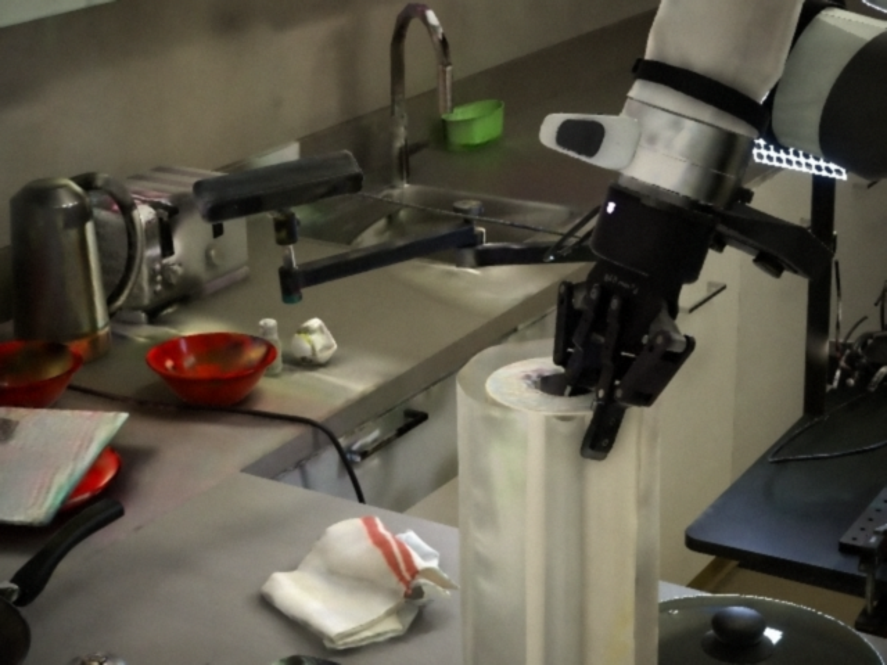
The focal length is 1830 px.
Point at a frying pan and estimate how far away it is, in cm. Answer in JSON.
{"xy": [46, 560], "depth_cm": 180.8}
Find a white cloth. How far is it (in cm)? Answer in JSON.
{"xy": [372, 579], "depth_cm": 182.8}
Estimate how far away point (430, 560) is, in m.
1.897
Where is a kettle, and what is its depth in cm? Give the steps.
Position in the image: (49, 263)
Endpoints: (11, 271), (141, 266)
Span in the image = sqrt((141 - 11)^2 + (271 - 266)^2) = 130 px
Physical span: about 18.3 cm
Depth = focal length * physical span / span in the image = 1830 * 18.3 / 130 = 257.6 cm
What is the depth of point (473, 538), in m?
1.238
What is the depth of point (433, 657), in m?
1.749
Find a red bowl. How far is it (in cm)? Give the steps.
Position in the image: (222, 362)
Endpoints: (151, 369), (265, 369)
Span in the image = 265 - 151 = 114 px
Physical span: about 14.4 cm
Depth = focal length * physical span / span in the image = 1830 * 14.4 / 114 = 231.2 cm
